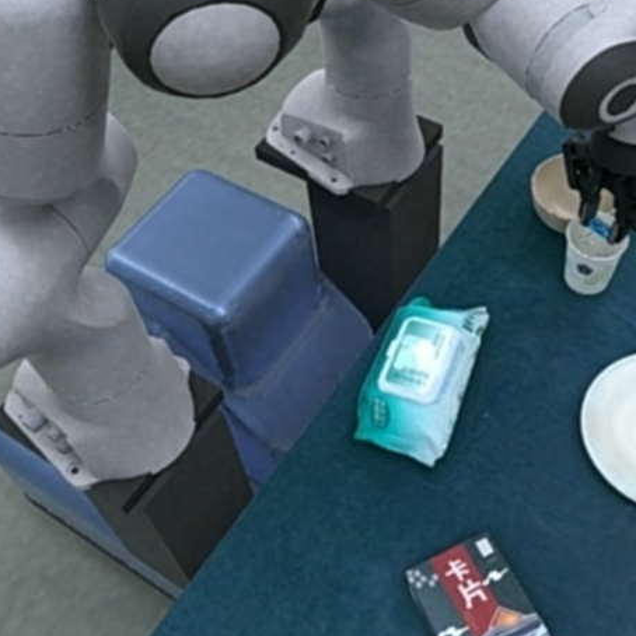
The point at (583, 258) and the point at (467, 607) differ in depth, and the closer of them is the point at (467, 607).
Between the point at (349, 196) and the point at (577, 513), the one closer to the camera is the point at (577, 513).
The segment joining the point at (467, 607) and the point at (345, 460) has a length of 20.9 cm.
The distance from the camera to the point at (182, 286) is 109.4 cm.
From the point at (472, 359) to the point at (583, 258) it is 17.5 cm.
